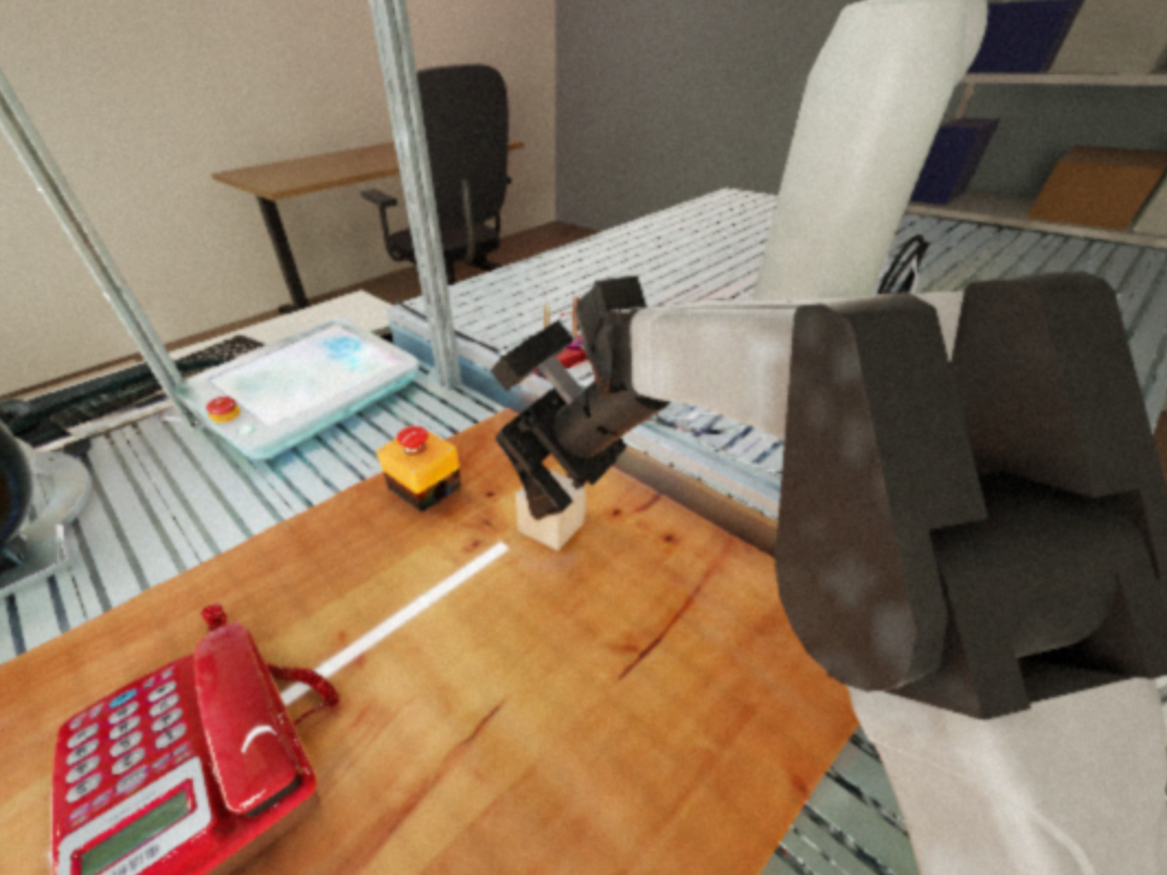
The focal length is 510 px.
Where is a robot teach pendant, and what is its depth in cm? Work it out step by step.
Location: (290, 402)
Edge pixels: (208, 426), (396, 348)
Size in pixels = √((396 − 208)² + (426 − 348)²) = 204 px
Real size ≈ 32.7 cm
Depth = focal length × real size / size in pixels = 510 × 32.7 / 204 = 81.8 cm
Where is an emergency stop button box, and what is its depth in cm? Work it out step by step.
Location: (424, 459)
Edge pixels: (396, 438), (445, 495)
Size in pixels = √((445 − 396)² + (495 − 438)²) = 75 px
Real size ≈ 9.7 cm
Depth = focal length × real size / size in pixels = 510 × 9.7 / 75 = 66.0 cm
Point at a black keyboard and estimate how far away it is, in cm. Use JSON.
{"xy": [126, 398], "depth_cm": 87.5}
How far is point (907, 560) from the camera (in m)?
0.142
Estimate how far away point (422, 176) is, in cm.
68.5
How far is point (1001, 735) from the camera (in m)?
0.142
